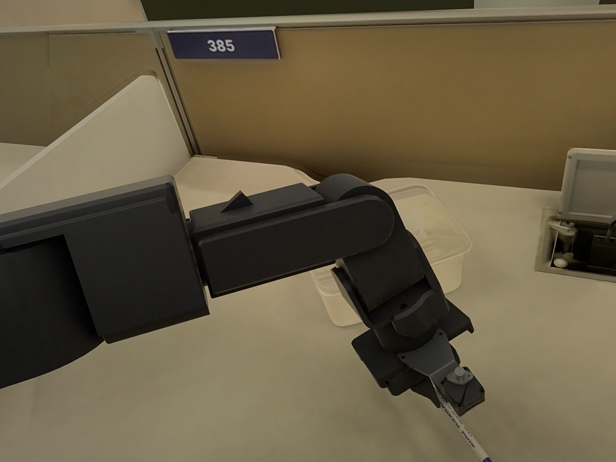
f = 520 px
Prompt: Distance of the white pen at (481, 455) from the lens? A rough figure will do. Don't use digits.
Response: forty-eight centimetres

Prompt: Measure how far the white pen at (481, 455) and the spot at pixel (119, 39) are from each other. A rough figure will do. Don't use digits.
Response: ninety-four centimetres

Prompt: Estimate depth: the spot at pixel (544, 275). A rough figure will do. Don't use digits.
Response: sixty-nine centimetres

Prompt: what is distance of the spot at pixel (450, 186) to the camera
A rough figure will do. Don't use digits.
Response: eighty-seven centimetres

